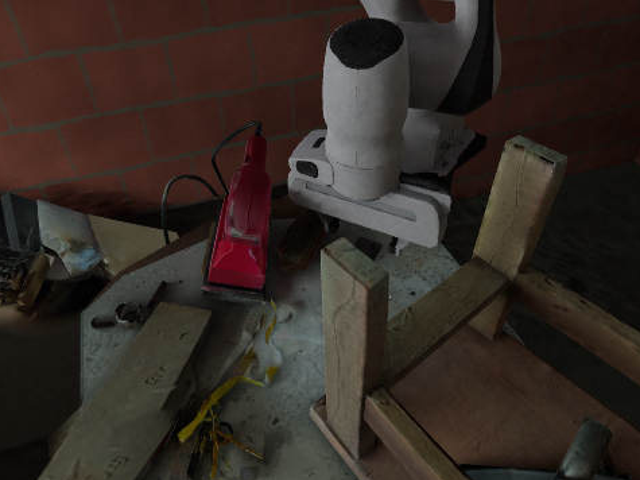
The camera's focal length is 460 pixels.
Depth check: which is nearer the camera, the point at (338, 316) or the point at (77, 278)?
=> point at (338, 316)
What depth does the camera see the point at (103, 433) at, in inches? Digits only.
=> 19.3
how far the point at (103, 433) from the point at (392, 206)
Use inches. Digits only.
=> 15.6
What's the spatial distance between the point at (505, 177) and the point at (581, 457), in inches? Digits only.
=> 9.5
Estimate how far from the lens the point at (505, 177) is. Use inches. Digits only.
=> 17.2
Distance, the point at (457, 128) to the point at (338, 316), in inches? Digits only.
=> 23.1
